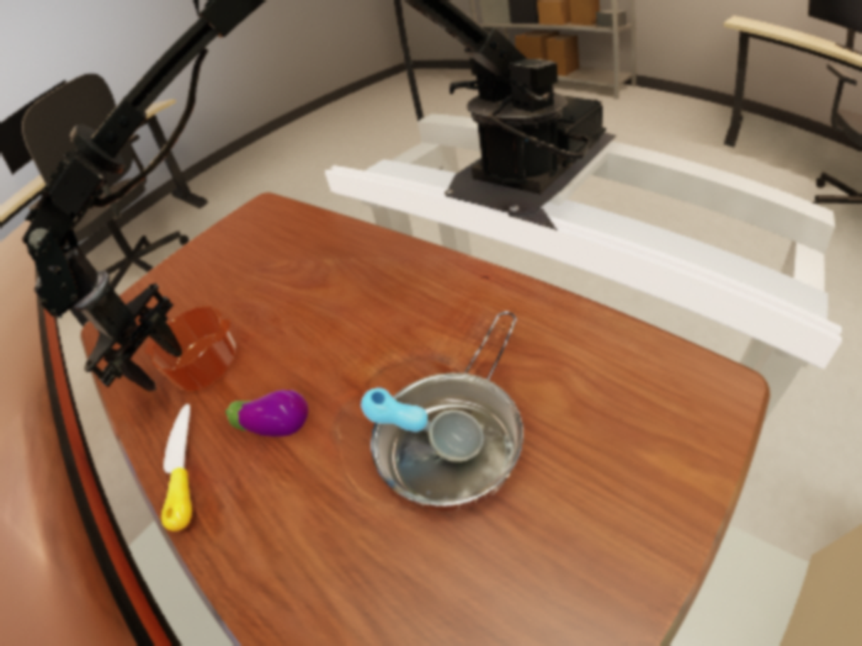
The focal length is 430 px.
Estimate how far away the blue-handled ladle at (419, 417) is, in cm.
28.7
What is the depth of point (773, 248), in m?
1.340
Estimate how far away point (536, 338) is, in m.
0.351
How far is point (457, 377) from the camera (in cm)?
30.3
